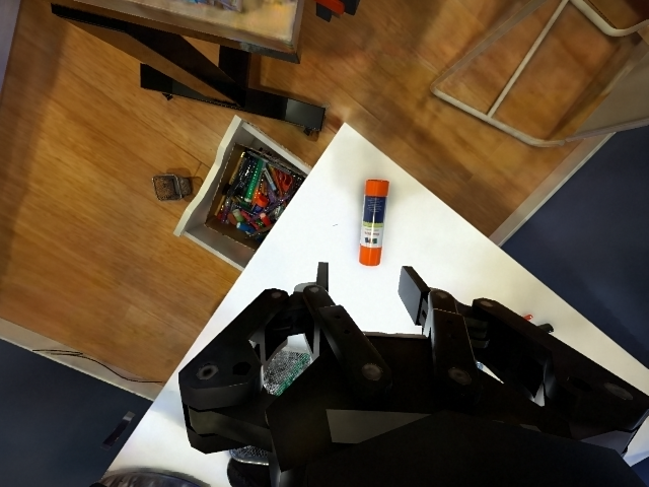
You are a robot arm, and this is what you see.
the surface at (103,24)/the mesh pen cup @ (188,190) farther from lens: mesh pen cup @ (188,190)
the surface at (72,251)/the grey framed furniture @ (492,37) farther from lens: surface at (72,251)
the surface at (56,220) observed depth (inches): 43.7
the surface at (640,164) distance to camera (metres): 0.718
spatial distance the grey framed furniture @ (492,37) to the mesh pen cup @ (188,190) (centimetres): 107.2
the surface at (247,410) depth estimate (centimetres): 7.1
